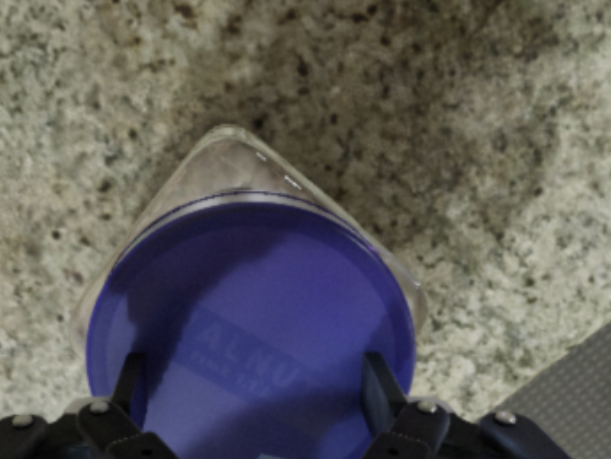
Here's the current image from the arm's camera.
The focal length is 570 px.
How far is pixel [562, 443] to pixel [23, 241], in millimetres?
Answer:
1604 millimetres.
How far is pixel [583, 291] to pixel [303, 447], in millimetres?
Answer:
266 millimetres.
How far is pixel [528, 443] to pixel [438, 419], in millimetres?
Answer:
21 millimetres.
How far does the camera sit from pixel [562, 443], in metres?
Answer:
1.577 metres.
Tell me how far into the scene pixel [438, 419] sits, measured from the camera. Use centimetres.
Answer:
14.7 centimetres.
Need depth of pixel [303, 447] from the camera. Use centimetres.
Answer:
20.0 centimetres.
